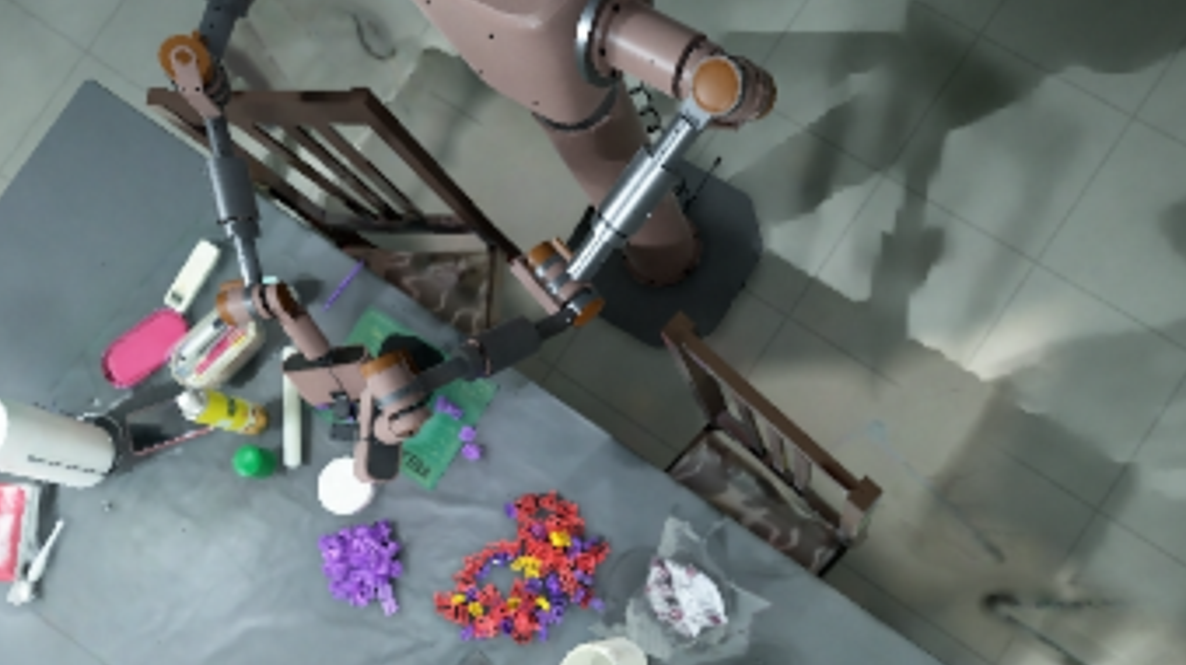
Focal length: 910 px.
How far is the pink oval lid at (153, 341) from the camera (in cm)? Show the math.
Physical size ~ 18.9 cm
Opposite edges: (106, 377), (185, 318)
Apparent size = sqrt((185 - 106)**2 + (377 - 318)**2) = 99 px
Depth = focal length * physical size / apparent size = 910 * 18.9 / 99 = 173.7 cm
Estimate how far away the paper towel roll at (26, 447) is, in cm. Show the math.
Physical size ~ 11.4 cm
Opposite edges: (21, 475), (35, 410)
Apparent size = sqrt((35 - 21)**2 + (475 - 410)**2) = 66 px
Depth = focal length * physical size / apparent size = 910 * 11.4 / 66 = 157.2 cm
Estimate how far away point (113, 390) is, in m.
1.728
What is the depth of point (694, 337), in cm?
132.2
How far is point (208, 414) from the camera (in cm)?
152.1
